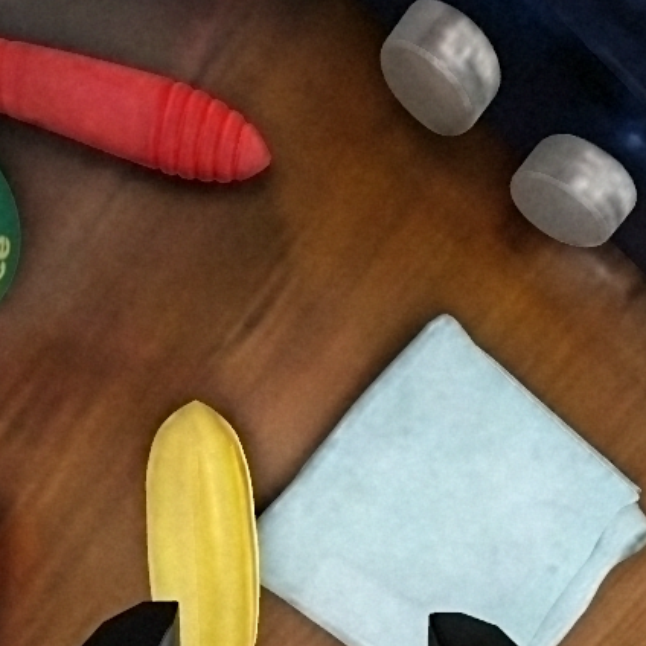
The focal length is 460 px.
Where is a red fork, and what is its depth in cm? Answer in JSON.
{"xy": [191, 136], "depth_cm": 11.6}
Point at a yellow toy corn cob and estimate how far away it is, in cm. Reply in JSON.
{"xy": [189, 482], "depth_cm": 11.7}
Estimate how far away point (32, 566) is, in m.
0.15
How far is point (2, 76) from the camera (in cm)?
11.3
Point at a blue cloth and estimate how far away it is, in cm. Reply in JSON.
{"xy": [527, 491], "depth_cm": 14.8}
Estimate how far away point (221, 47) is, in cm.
12.8
